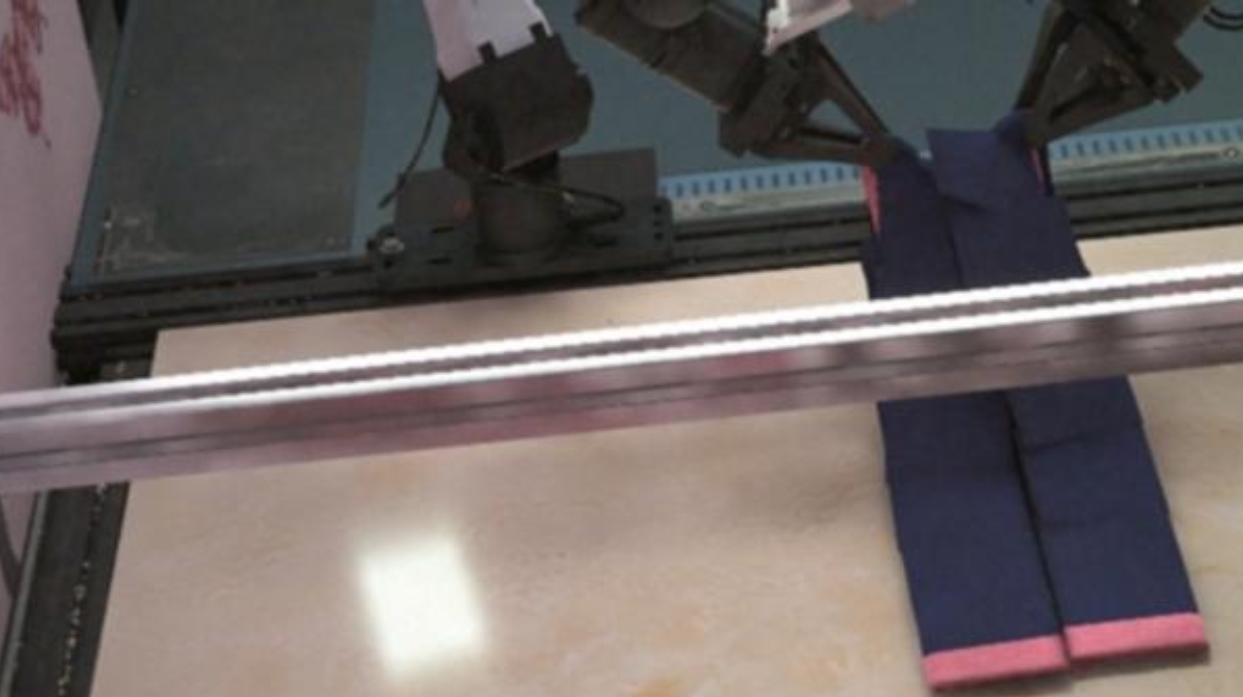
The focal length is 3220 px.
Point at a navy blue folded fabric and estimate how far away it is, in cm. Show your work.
Position in the image: (1010, 483)
Edges: (897, 549), (1167, 506)
Size in the image = sqrt((1167 - 897)^2 + (549 - 506)^2) = 273 px
True size ≈ 15.9 cm
Depth = focal length * true size / size in the image = 3220 * 15.9 / 273 = 187.5 cm
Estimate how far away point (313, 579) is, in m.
1.894
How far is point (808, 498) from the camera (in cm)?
191.3
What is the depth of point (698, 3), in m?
1.809
